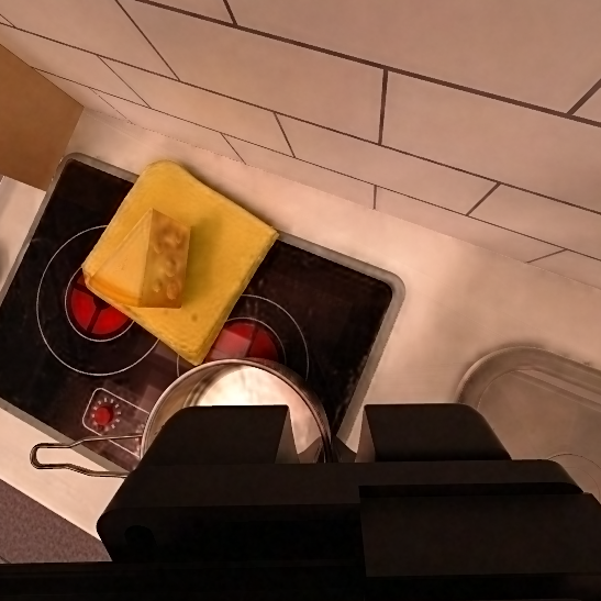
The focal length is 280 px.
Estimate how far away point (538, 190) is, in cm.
10.6
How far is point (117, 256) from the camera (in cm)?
15.6
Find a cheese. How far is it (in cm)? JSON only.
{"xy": [133, 262], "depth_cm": 15.4}
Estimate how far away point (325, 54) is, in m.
0.09
